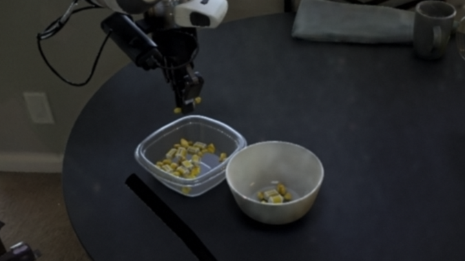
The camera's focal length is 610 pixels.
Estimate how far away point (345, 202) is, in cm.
104.9
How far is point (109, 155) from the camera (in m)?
1.14
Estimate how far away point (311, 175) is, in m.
1.04
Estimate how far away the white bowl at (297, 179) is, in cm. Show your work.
Physical span ≈ 16.0 cm
Edges: (228, 163), (315, 198)
Span in the image = sqrt((315 - 228)^2 + (198 - 163)^2) = 94 px
Distance from the camera = focal length * physical span / span in the image = 610 * 16.0 / 94 = 103.8 cm
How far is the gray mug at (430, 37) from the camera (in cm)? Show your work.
Physical span ≈ 13.3 cm
Edges: (427, 59), (437, 0)
Span in the image = sqrt((437 - 427)^2 + (59 - 0)^2) = 60 px
Distance from the camera = focal length * physical span / span in the image = 610 * 13.3 / 60 = 135.2 cm
